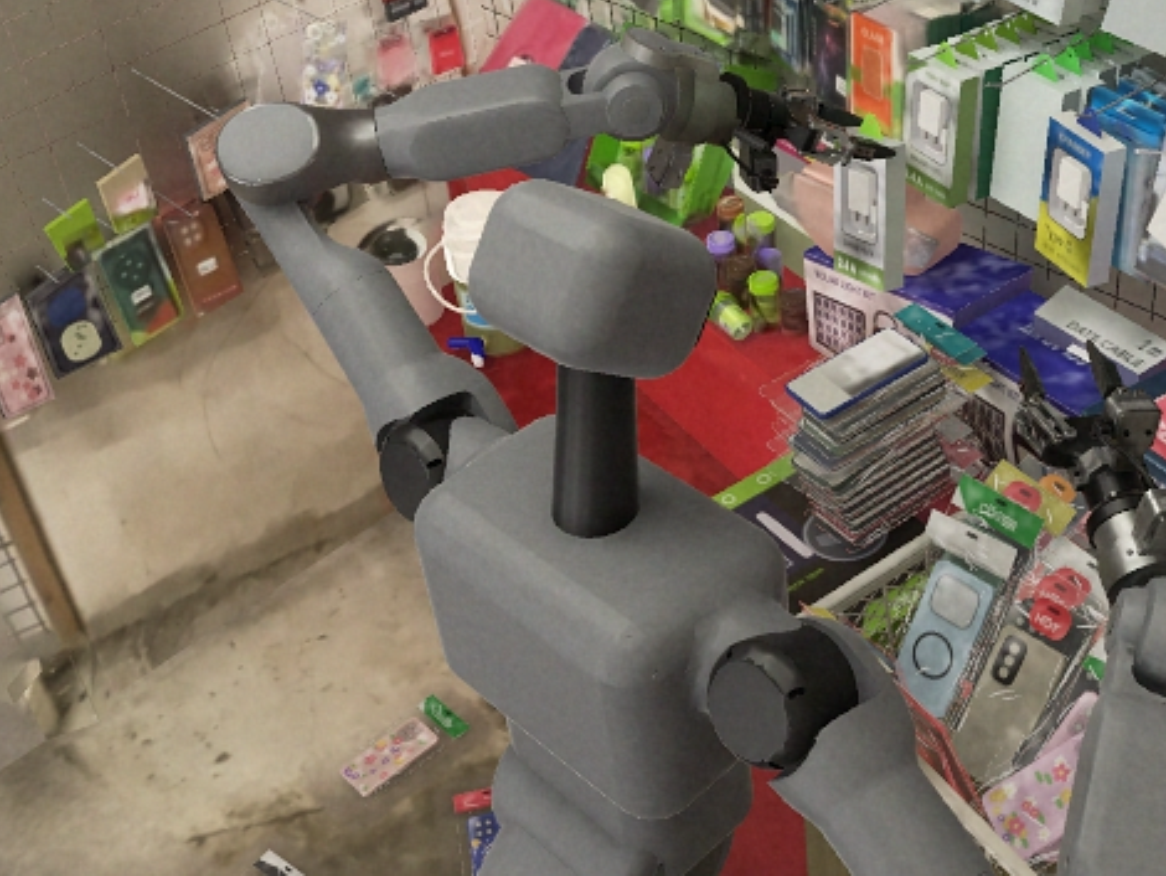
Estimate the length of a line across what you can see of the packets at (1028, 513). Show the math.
True size ~ 11.6 cm
Edge pixels: (980, 476), (1064, 542)
Size in the image = sqrt((1064 - 980)**2 + (542 - 476)**2) = 107 px
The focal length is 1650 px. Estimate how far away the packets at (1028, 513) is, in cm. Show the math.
Depth = focal length * true size / size in the image = 1650 * 11.6 / 107 = 178.9 cm
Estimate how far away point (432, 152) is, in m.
1.57
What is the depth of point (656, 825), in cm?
144.1
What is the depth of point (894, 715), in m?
1.24
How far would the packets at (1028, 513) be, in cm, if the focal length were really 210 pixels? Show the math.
Depth = focal length * true size / size in the image = 210 * 11.6 / 107 = 22.8 cm
